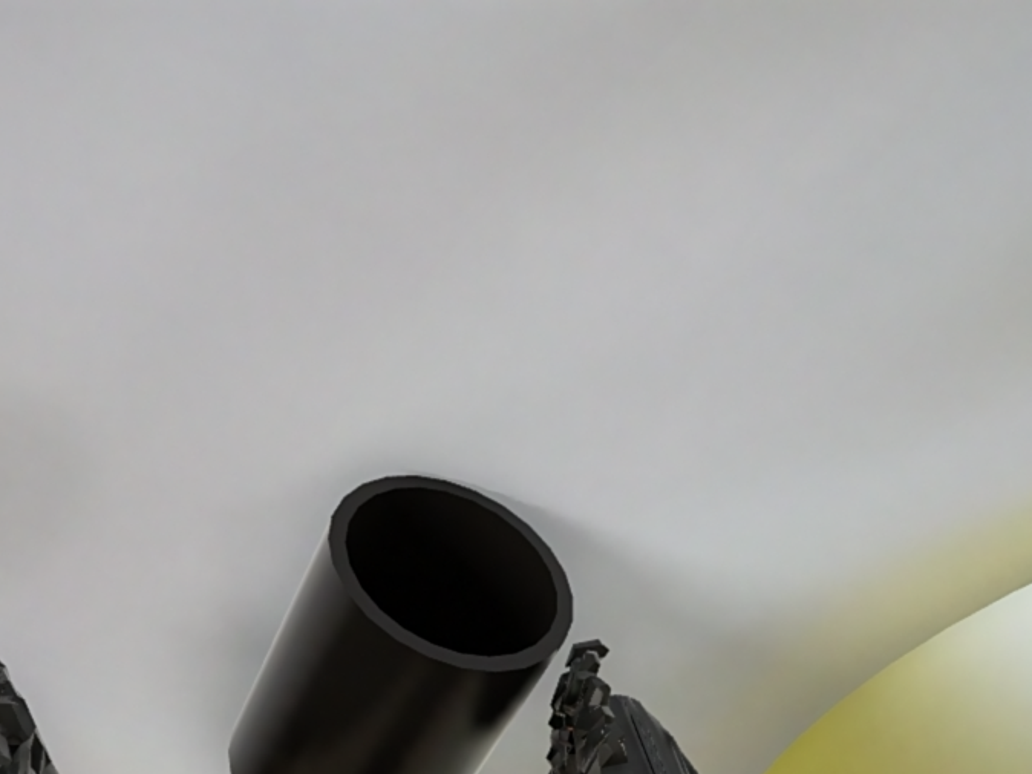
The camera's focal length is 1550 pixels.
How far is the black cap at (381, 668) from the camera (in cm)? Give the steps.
Real size: about 1.7 cm
Edges: (289, 607), (497, 744)
Apparent size = sqrt((497 - 289)^2 + (744 - 607)^2) = 249 px
Depth = focal length * real size / apparent size = 1550 * 1.7 / 249 = 10.6 cm
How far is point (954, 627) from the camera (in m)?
0.122
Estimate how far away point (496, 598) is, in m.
0.114
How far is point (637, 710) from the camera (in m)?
0.102
